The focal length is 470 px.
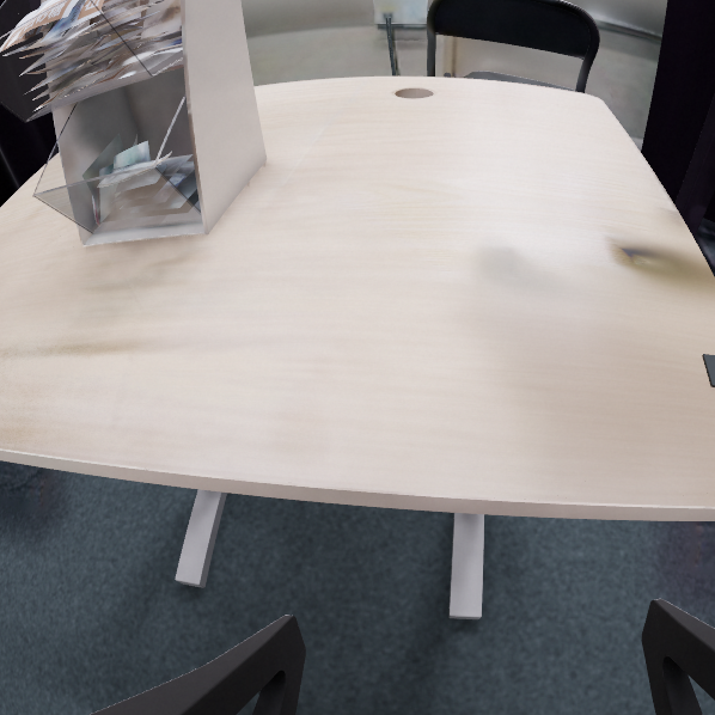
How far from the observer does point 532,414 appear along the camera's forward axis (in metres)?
0.205

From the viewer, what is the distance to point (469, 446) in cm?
19.7

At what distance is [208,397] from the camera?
23.3cm

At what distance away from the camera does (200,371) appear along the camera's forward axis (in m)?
0.246

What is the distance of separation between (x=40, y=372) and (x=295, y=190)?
233 mm

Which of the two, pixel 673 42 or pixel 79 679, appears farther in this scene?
pixel 673 42

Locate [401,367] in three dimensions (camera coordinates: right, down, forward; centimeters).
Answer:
(2.2, 0.5, 23.1)

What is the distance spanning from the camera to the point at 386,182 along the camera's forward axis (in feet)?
1.173

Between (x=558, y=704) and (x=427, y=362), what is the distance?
789 mm

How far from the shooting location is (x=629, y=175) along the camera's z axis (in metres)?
0.361

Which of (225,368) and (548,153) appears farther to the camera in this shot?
(548,153)

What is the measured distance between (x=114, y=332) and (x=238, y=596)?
0.741m

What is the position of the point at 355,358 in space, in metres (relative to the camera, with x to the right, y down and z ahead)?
(-0.001, 0.000, 0.238)

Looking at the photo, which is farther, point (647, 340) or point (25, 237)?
point (25, 237)

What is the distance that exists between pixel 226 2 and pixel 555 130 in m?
0.339

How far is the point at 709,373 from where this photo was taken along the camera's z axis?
8.14 inches

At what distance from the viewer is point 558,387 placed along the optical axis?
0.213 metres

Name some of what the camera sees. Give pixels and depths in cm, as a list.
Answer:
- black folding chair [480, 8]: 95.2 cm
- white organizer [181, 43]: 25.3 cm
